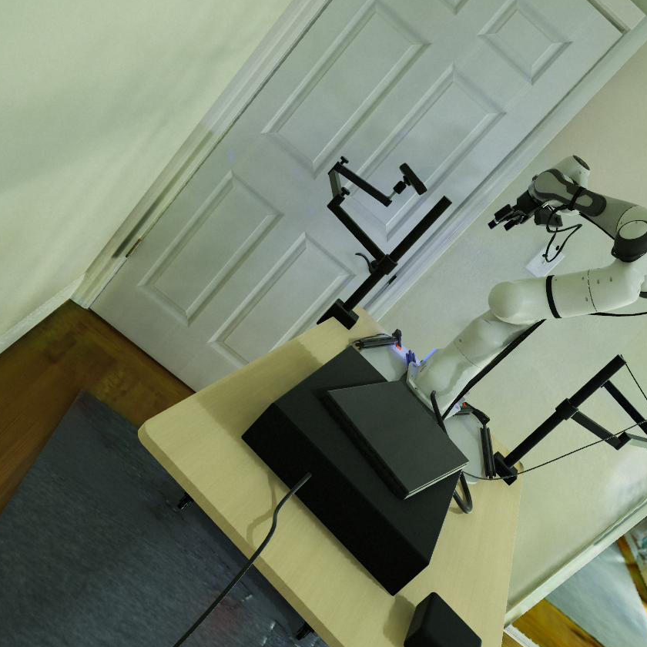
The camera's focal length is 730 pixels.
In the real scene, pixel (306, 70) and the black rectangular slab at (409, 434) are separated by 1.50 metres, point to point.
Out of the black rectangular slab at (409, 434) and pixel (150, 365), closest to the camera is the black rectangular slab at (409, 434).
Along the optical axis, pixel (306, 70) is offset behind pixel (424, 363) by 0.43 metres.
